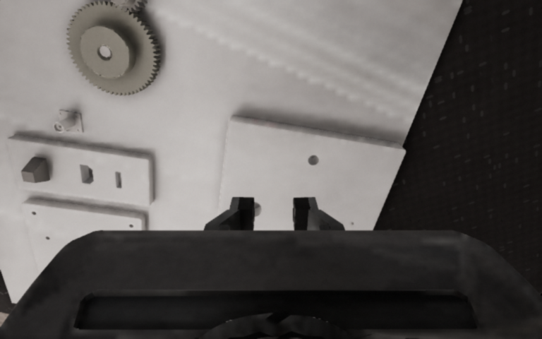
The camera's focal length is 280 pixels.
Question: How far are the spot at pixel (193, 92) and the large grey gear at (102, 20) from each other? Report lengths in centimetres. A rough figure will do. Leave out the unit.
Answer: 8

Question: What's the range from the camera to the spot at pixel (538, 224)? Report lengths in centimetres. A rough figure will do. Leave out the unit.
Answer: 30

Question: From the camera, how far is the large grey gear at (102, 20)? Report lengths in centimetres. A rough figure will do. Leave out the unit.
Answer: 19

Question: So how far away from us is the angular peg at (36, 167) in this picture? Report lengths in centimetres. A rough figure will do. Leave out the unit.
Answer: 23

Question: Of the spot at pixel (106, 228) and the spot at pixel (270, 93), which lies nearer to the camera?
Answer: spot at pixel (270, 93)

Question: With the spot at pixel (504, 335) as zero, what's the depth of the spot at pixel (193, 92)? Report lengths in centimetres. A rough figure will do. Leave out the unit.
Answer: 14

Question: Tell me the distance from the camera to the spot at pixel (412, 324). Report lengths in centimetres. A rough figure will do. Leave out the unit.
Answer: 10

